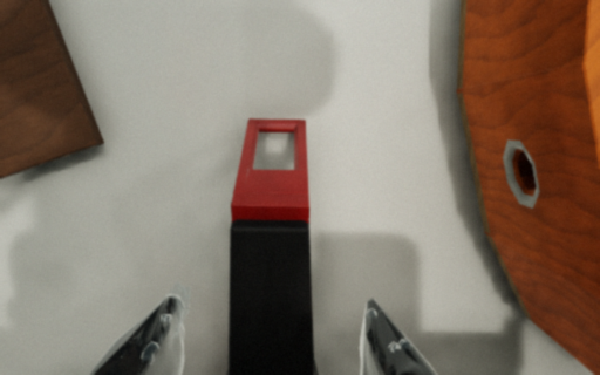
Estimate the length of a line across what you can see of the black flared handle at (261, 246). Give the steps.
Real size ≈ 1.7 cm
Endpoints: (229, 246), (310, 246)
Size in the image = 310 - 229 = 81 px
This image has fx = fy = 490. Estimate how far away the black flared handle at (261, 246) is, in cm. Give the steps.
Depth = focal length · real size / size in the image = 490 · 1.7 / 81 = 10.3 cm
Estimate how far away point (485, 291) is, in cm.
14.4
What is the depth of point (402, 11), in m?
0.133
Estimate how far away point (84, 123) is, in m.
0.129
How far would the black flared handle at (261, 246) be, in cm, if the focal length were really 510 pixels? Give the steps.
Depth = focal length · real size / size in the image = 510 · 1.7 / 81 = 10.7 cm
